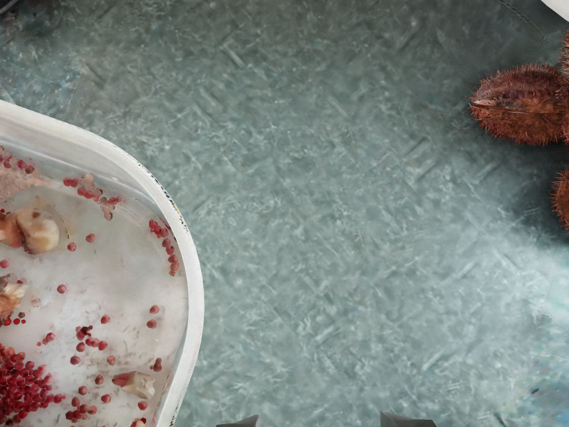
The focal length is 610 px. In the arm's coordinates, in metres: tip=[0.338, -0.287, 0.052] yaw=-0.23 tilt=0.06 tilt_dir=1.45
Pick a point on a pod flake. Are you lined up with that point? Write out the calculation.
Pod flake: pixel (10, 296)
Spot straight below the gripper: (311, 372)
Offset right in the picture: about -0.151 m
Offset up in the picture: about 0.044 m
Picture right, in the arm's axes = (cos(yaw), sin(yaw)) = (cos(-0.23), sin(-0.23)) = (0.974, -0.228)
Picture up, in the arm's axes = (-sin(yaw), cos(yaw)) = (0.228, 0.974)
Move = offset right * picture right + offset up * picture up = -0.151 * (0.974, -0.228) + 0.044 * (0.228, 0.974) = (-0.137, 0.077) m
Target = tip + move = (0.338, -0.287) + (-0.137, 0.077) = (0.201, -0.210) m
Distance to move = sqrt((-0.137)^2 + 0.077^2) = 0.157 m
Lined up (within 0.02 m)? 0.157 >= 0.02, so no
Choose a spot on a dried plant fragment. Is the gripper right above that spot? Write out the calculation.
Dried plant fragment: pixel (24, 236)
Spot straight below the gripper: (311, 372)
Offset right in the picture: about -0.146 m
Offset up in the picture: about 0.074 m
Picture right, in the arm's axes = (cos(yaw), sin(yaw)) = (cos(-0.23), sin(-0.23)) = (0.974, -0.228)
Picture up, in the arm's axes = (-sin(yaw), cos(yaw)) = (0.228, 0.974)
Move = offset right * picture right + offset up * picture up = -0.146 * (0.974, -0.228) + 0.074 * (0.228, 0.974) = (-0.125, 0.105) m
Target = tip + move = (0.338, -0.287) + (-0.125, 0.105) = (0.213, -0.182) m
Distance to move = sqrt((-0.125)^2 + 0.105^2) = 0.163 m
Lined up (within 0.02 m)? 0.163 >= 0.02, so no
